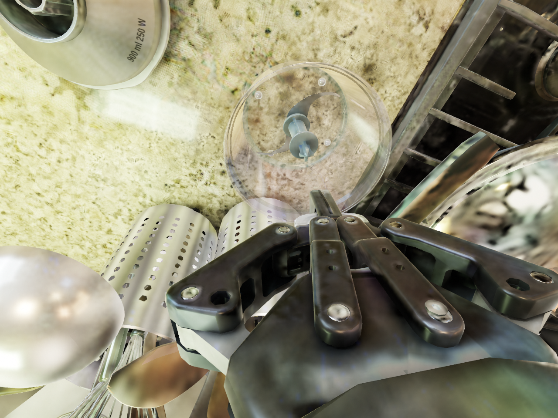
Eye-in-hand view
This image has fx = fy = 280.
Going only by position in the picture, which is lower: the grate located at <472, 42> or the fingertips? The fingertips.
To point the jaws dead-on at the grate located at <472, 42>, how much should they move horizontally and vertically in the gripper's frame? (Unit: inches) Right by 6.5 inches; up by 3.9 inches.
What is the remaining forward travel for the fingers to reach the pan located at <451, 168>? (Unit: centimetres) 4.8 centimetres.
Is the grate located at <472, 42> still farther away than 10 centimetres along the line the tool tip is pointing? Yes.
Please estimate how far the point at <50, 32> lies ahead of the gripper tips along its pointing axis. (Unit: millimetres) 99 millimetres.
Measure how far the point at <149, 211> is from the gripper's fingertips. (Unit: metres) 0.261 metres.
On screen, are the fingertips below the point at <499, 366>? No.
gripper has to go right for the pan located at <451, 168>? Yes.
